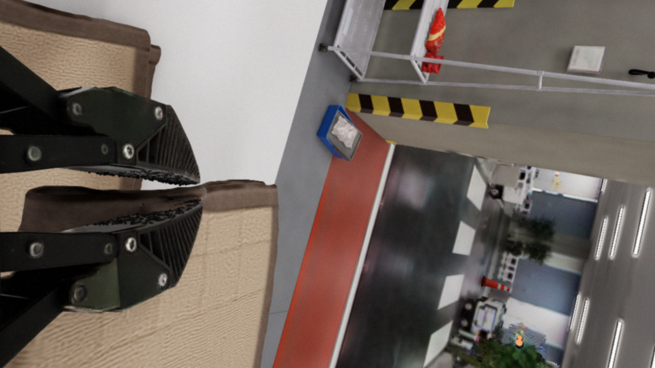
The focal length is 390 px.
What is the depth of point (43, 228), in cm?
14.8
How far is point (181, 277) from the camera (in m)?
0.211
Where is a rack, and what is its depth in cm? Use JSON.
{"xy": [346, 37], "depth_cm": 199.7}
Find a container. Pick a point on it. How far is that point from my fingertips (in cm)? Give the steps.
Where the fingertips would meet: pixel (189, 193), depth ≈ 19.8 cm
Container: pixel (338, 135), depth ≈ 211.1 cm
Ahead = object depth − fingertip depth = 211.1 − 19.8 = 191.3 cm
Right of the fingertips ≈ 10.7 cm
Down from the fingertips ≈ -23.4 cm
Total distance = √(ahead² + right² + down²) = √(191.3² + 10.7² + (-23.4)²) = 193.0 cm
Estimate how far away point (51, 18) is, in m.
0.257
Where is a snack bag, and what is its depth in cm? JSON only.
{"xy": [435, 44], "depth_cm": 189.0}
